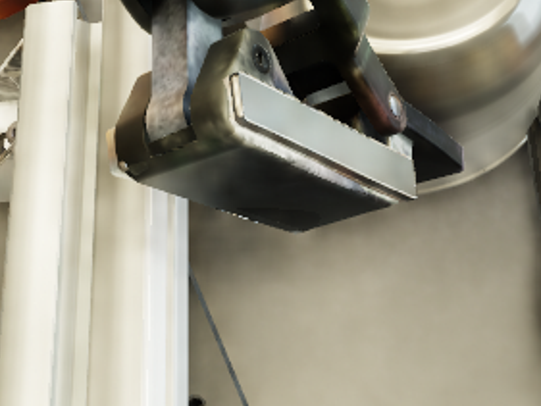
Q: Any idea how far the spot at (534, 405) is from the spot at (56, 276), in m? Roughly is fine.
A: 0.13m
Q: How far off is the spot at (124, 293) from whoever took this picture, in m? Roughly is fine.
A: 0.20m
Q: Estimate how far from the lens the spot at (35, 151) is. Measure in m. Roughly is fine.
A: 0.22m
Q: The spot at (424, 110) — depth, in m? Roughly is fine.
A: 0.21m
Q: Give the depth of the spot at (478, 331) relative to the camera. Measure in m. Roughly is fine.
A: 0.23m
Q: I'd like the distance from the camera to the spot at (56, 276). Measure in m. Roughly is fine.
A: 0.21m
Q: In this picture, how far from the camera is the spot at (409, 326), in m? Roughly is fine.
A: 0.24m
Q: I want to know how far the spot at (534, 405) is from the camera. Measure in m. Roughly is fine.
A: 0.22m
